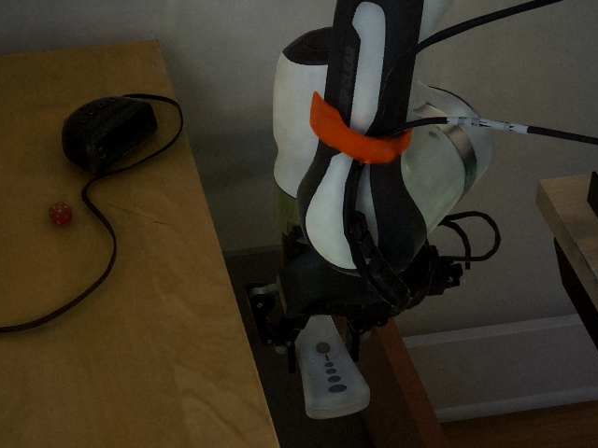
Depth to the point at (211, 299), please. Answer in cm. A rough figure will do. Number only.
107
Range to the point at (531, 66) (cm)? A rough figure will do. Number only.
164
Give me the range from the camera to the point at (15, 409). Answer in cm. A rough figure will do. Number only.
96
